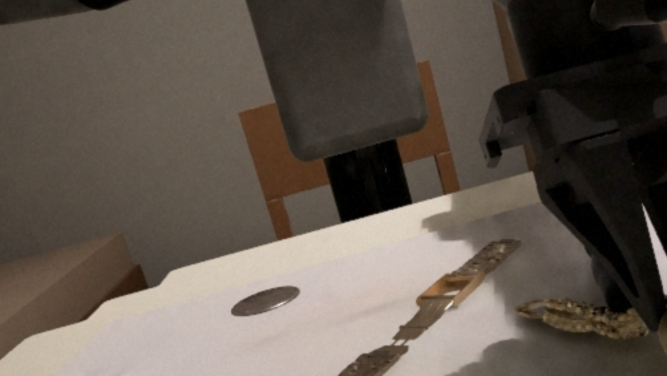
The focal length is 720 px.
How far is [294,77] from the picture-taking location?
0.82 meters

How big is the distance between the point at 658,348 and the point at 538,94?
0.12 m

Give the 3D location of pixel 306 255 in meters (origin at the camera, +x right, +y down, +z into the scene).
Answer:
(-0.024, 0.062, 0.647)

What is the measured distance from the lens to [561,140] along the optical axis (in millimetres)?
258

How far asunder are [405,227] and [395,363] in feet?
0.98

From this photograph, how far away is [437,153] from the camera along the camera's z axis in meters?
1.57

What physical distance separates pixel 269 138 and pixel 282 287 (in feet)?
3.41

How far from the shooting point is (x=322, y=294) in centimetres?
50.3

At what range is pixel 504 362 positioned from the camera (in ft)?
1.05

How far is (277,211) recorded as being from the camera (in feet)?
5.17

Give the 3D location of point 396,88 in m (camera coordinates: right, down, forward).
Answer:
(0.073, -0.112, 0.825)

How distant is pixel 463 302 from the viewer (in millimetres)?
409

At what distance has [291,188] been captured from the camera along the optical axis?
5.182 feet

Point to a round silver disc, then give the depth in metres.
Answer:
(261,298), 0.529 metres
